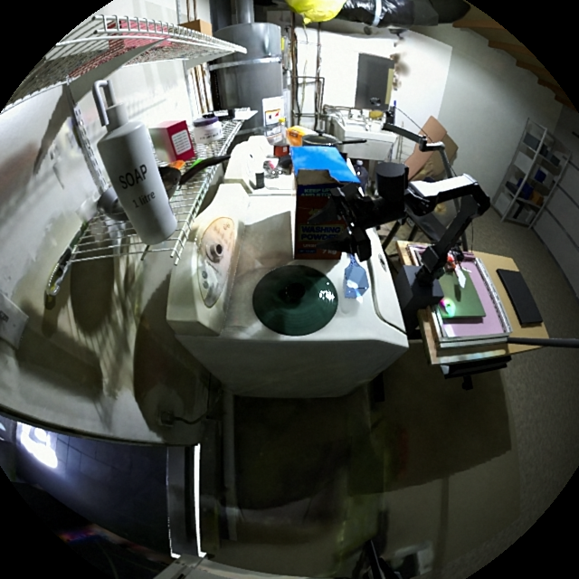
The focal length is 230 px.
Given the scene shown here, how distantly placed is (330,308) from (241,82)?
1542 millimetres

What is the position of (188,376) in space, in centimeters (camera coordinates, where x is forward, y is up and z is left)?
(106.0, -44.6, 51.5)

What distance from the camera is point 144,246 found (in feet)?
2.364

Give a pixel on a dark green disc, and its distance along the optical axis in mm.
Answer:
[278,292], 661 mm

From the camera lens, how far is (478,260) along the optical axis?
914 mm

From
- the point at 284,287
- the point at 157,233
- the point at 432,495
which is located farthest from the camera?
the point at 432,495

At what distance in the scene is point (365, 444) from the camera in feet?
3.684

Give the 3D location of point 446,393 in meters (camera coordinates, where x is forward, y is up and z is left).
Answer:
(1.260, -0.730, -1.096)

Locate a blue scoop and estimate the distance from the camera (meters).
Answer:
[358, 284], 0.689 meters

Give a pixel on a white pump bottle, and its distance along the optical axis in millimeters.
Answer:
(137, 189), 269 millimeters

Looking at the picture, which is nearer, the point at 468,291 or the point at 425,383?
the point at 468,291

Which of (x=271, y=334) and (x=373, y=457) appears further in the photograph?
(x=373, y=457)

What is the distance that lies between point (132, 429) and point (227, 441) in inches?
29.84

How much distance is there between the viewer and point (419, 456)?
1035mm

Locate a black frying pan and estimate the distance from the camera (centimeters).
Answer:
[168, 182], 48.8 centimeters

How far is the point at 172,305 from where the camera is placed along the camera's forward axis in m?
0.534

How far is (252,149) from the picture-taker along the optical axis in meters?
1.104

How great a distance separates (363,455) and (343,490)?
0.248 metres

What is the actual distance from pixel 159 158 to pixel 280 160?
0.768 metres

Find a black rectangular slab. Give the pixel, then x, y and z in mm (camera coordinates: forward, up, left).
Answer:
[520, 301], at (769, -62, -1173)

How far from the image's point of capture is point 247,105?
1.226m

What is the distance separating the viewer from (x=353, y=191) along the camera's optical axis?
0.391m

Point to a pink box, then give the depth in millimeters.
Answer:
(171, 141), 499 millimeters
